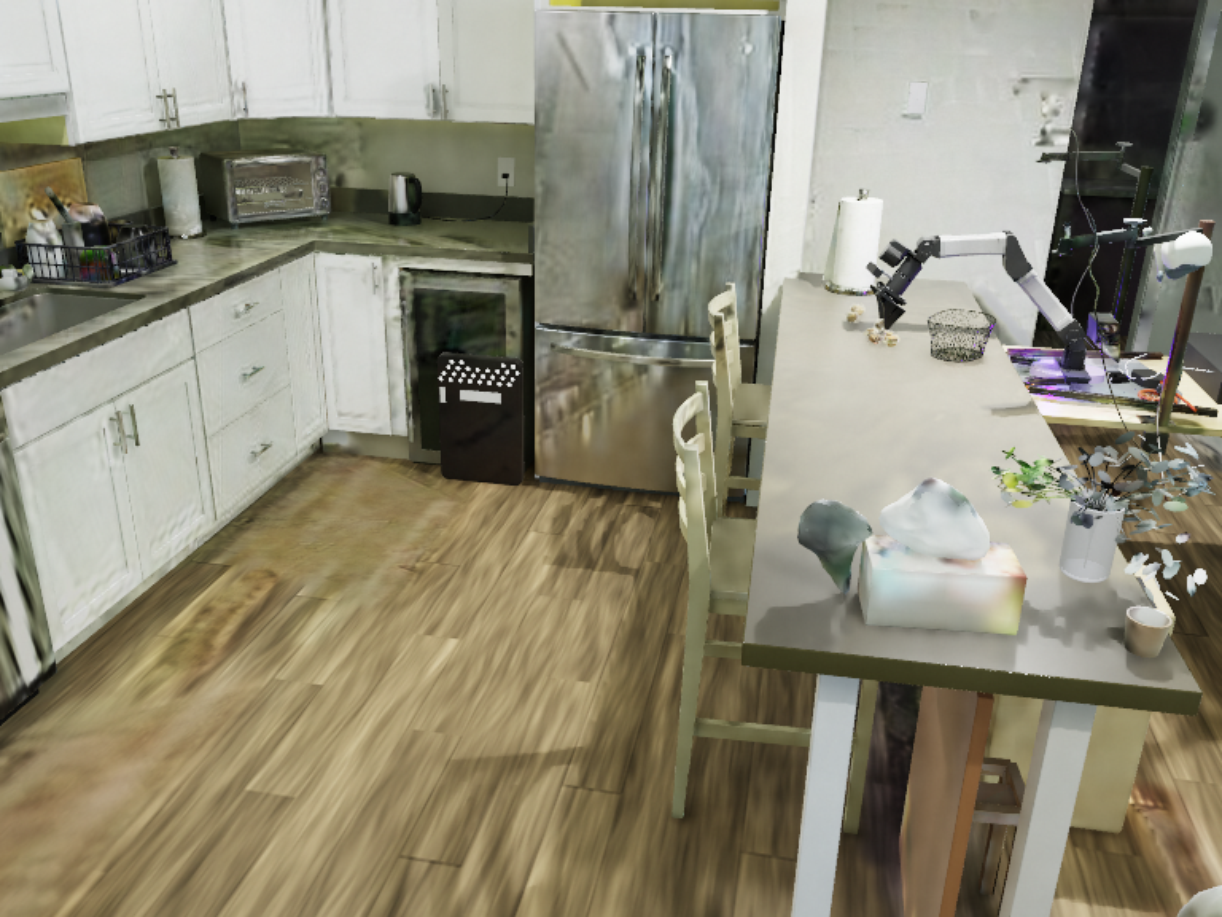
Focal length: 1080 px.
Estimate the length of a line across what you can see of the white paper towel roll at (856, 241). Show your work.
True span ≈ 17.4 cm
Endpoints: (830, 238), (878, 244)
Span in the image = √((878 − 830)² + (244 − 238)²) = 48 px
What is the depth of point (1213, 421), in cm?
290.5
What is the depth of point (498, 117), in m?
4.214
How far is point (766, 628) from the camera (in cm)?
164.1
